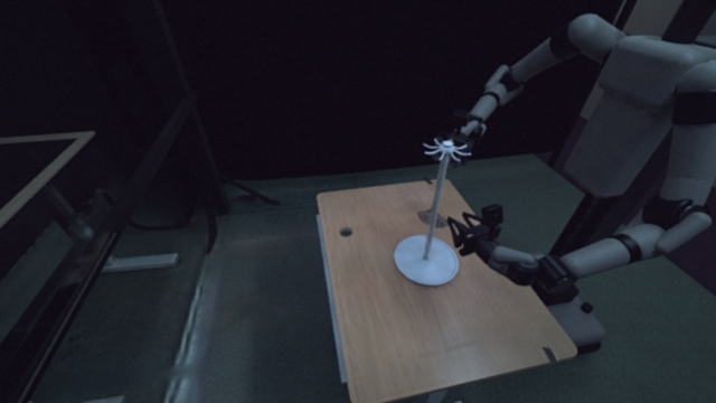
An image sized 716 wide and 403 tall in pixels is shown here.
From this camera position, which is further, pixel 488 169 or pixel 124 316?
pixel 488 169

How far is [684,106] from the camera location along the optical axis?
58.5cm

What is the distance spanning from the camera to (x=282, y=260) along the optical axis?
5.741 feet

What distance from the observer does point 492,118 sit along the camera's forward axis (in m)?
2.128

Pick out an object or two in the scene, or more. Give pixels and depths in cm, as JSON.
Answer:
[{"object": "white utensil stand", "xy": [417, 253], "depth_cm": 100.7}]

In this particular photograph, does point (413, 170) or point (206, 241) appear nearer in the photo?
point (206, 241)

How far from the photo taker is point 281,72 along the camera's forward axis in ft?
5.544

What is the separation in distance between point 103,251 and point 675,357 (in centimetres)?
223.0

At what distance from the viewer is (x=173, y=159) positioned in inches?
73.16

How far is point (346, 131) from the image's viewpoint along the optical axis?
1965mm

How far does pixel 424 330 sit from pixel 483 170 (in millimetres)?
2009

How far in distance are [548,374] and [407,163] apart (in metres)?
1.459

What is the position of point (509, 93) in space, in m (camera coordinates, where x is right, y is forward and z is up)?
(0.538, 1.062, 0.383)

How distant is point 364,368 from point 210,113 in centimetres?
166.1

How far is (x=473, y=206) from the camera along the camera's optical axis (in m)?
2.148

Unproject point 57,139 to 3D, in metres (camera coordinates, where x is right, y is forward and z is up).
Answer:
(-1.329, 1.324, 0.275)

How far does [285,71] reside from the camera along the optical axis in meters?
1.682

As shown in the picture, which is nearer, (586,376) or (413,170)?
(586,376)
